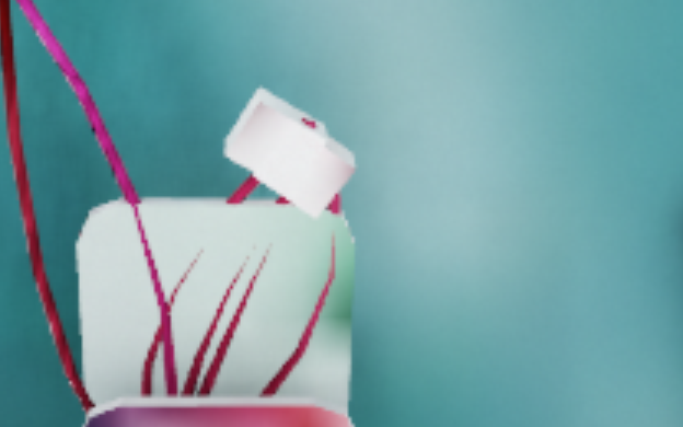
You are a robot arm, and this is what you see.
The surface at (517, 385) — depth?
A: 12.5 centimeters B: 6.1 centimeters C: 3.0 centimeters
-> A
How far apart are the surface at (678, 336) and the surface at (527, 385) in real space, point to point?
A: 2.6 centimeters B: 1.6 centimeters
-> B
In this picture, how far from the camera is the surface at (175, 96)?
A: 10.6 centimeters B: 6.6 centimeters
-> A
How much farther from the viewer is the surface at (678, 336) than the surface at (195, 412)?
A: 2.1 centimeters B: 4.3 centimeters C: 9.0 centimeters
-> B
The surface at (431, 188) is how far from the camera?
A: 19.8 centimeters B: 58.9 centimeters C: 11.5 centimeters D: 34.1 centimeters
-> C
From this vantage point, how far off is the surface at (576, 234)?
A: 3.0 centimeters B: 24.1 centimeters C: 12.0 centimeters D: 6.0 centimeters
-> C
